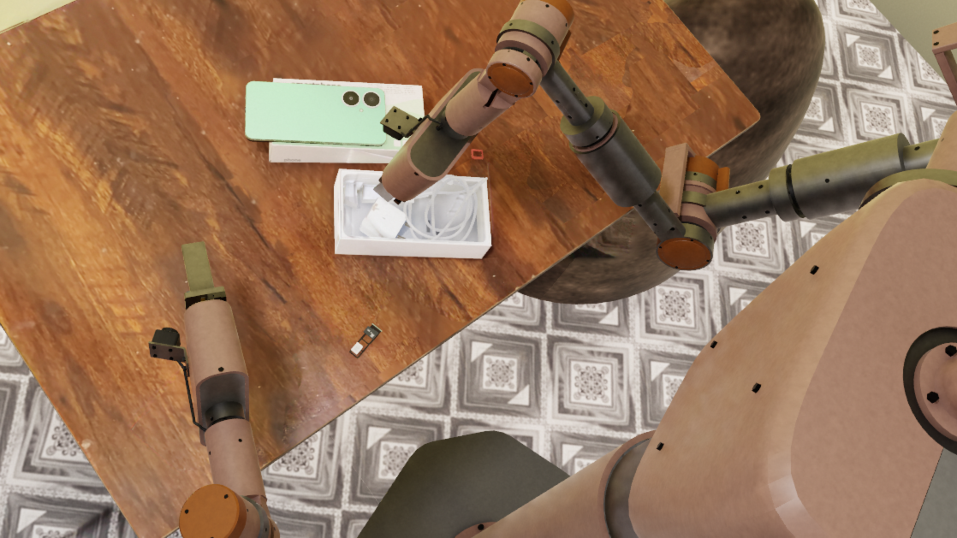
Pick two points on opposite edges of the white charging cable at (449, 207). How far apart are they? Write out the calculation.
Physical size ≈ 9.4 cm
Opposite edges: (404, 205), (476, 209)
Apparent size = √((476 − 404)² + (209 − 205)²) = 72 px
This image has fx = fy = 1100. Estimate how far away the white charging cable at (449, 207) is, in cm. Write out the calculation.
Distance from the camera = focal length × physical size / apparent size = 1100 × 9.4 / 72 = 143.6 cm
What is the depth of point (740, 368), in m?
0.845
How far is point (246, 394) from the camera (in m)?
1.044
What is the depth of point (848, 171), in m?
1.109
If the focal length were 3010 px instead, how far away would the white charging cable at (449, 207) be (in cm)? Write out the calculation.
Distance from the camera = focal length × physical size / apparent size = 3010 × 9.4 / 72 = 393.0 cm
